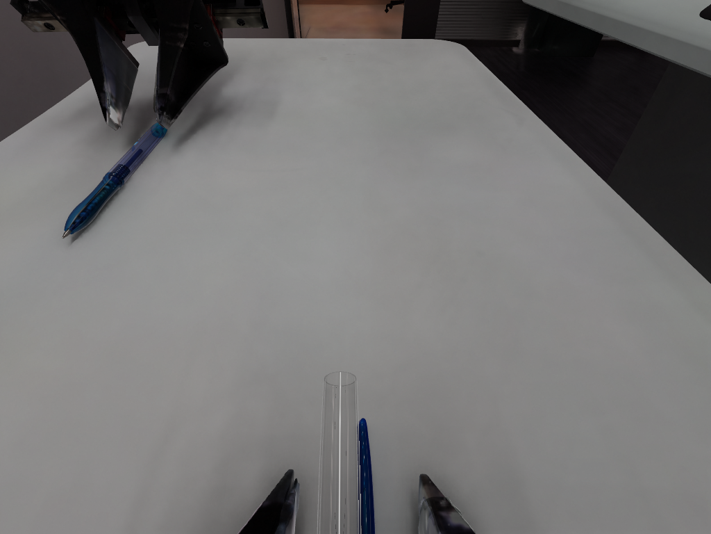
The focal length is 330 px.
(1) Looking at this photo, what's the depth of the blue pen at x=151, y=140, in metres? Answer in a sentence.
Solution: The distance from the camera to the blue pen at x=151, y=140 is 0.238 metres.
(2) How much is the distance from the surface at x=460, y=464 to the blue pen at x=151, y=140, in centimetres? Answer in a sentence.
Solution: A string stretched from the surface at x=460, y=464 to the blue pen at x=151, y=140 would measure 27.3 centimetres.
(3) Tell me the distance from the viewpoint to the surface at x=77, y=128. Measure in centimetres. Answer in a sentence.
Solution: The surface at x=77, y=128 is at a depth of 26.8 centimetres.
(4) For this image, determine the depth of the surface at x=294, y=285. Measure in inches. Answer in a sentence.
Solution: The distance between the lens and the surface at x=294, y=285 is 6.1 inches.
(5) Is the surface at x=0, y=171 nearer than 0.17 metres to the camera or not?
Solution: no
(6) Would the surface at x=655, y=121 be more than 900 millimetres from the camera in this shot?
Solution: no
